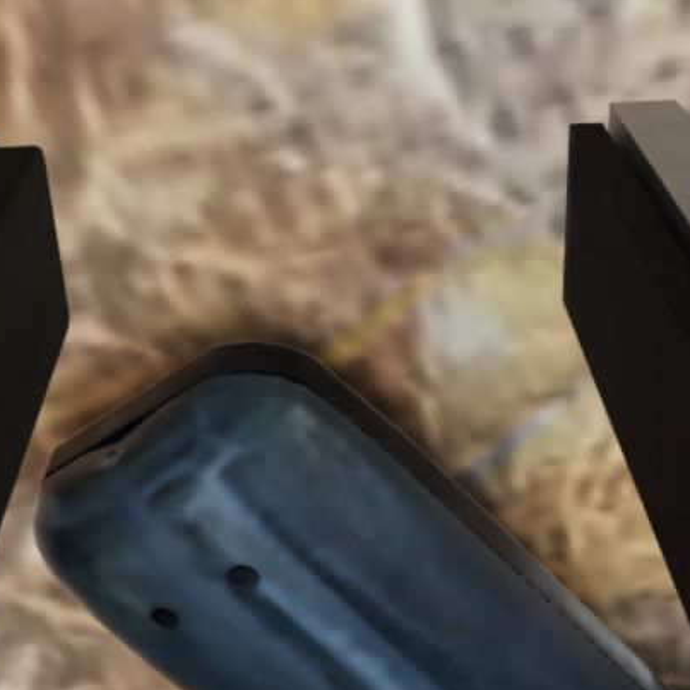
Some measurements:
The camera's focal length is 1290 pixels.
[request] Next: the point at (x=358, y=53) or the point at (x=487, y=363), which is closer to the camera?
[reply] The point at (x=358, y=53).
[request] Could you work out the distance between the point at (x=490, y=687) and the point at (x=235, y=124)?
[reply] About 7.5 centimeters.
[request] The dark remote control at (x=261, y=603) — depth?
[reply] About 14.8 centimeters.
